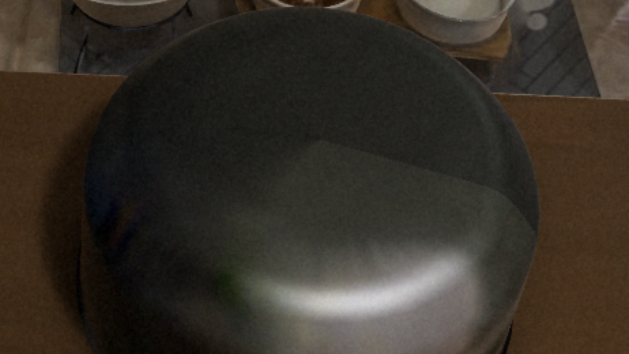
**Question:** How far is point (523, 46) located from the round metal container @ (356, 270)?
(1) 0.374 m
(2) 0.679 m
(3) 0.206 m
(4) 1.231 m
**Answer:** 4

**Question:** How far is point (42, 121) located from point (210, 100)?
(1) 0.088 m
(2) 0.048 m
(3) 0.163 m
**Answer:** 1

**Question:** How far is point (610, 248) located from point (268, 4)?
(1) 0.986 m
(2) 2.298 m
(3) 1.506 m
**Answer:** 1

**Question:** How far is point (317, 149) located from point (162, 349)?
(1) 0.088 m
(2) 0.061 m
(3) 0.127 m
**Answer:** 2

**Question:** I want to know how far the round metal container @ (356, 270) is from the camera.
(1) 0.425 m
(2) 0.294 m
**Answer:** 2

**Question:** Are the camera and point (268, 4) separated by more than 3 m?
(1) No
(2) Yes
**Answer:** 1

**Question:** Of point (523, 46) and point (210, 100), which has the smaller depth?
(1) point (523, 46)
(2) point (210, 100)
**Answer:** 2

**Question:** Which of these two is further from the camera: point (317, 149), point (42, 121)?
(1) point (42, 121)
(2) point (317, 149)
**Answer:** 1

